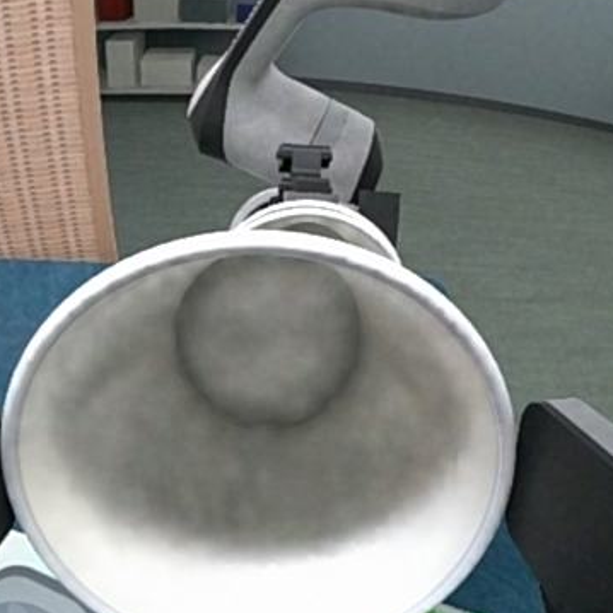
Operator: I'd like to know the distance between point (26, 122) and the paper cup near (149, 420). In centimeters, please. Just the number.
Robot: 74.0
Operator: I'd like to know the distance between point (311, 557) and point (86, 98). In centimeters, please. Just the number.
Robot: 75.0
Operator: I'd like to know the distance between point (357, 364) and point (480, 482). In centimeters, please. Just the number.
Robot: 7.1
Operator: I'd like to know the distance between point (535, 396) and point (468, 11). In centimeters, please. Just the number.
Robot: 147.1
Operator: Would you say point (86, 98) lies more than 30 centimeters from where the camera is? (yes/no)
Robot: yes
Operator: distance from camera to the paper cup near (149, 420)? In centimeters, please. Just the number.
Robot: 11.2
